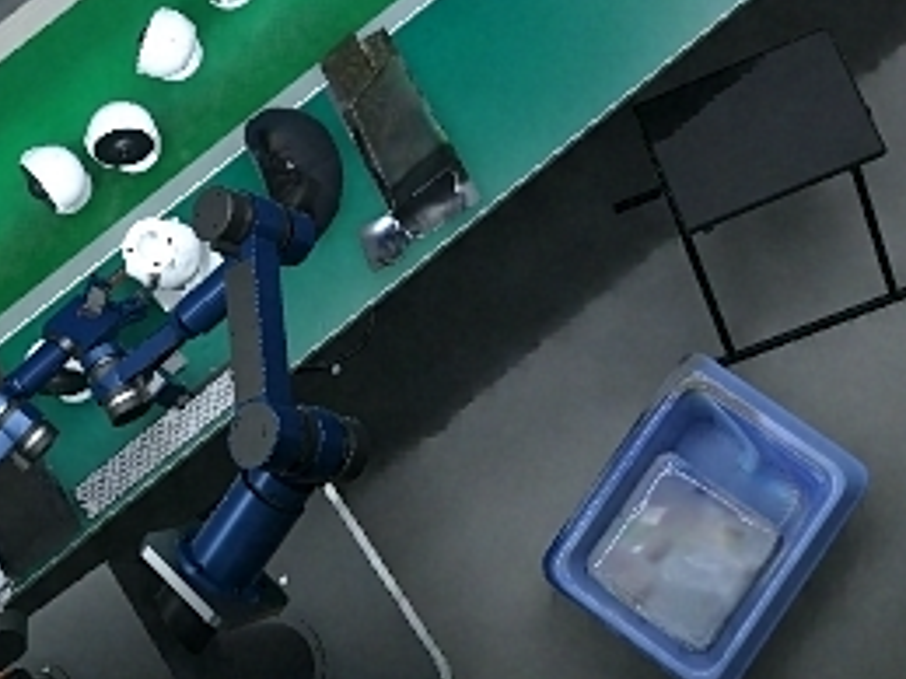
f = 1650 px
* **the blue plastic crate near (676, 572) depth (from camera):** 302 centimeters
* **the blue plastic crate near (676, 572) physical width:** 41 centimeters
